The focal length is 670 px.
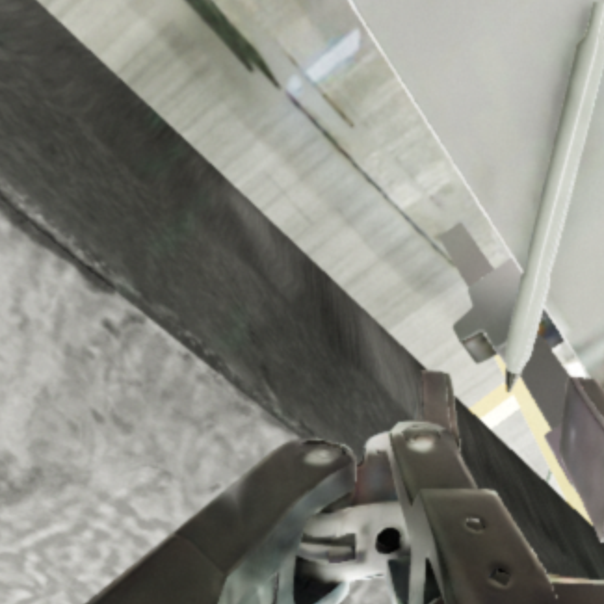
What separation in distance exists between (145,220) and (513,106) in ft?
0.427

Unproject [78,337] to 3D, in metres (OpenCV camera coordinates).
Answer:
(-0.065, 0.010, 0.204)

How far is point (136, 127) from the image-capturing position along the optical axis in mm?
278

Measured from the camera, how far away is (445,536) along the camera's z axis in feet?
0.280

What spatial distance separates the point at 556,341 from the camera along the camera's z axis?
1.027ft

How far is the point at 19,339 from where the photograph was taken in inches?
8.01

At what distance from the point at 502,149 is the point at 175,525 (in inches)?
6.71

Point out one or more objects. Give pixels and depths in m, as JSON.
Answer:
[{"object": "pen", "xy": [560, 177], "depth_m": 0.217}]

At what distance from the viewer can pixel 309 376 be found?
251mm

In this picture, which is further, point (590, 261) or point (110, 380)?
point (590, 261)

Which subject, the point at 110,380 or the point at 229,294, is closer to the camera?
the point at 110,380

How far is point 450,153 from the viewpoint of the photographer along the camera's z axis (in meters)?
0.223

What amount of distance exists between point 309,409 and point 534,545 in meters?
0.161

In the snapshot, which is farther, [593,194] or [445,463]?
[593,194]

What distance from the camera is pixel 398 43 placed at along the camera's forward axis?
0.207m

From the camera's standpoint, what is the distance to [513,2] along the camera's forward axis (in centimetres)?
20.1

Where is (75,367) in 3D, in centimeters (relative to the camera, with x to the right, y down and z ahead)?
(-6.7, 1.9, 20.9)
